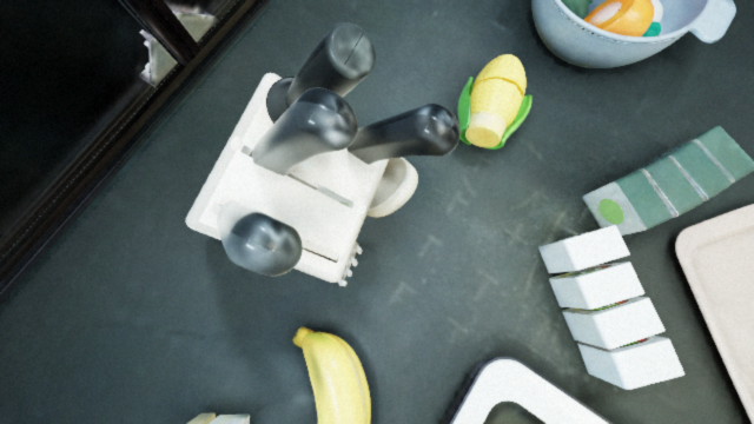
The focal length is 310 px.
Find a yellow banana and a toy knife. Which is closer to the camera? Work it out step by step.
Yellow banana: pixel (345, 382), depth ≈ 19.3 cm
Toy knife: pixel (377, 140), depth ≈ 11.6 cm
Depths: 11.6 < 19.3
Answer: toy knife
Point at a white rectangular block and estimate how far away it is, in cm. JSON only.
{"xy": [582, 295], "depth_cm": 19.5}
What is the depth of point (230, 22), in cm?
27.6
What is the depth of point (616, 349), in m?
0.190
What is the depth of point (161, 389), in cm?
22.3
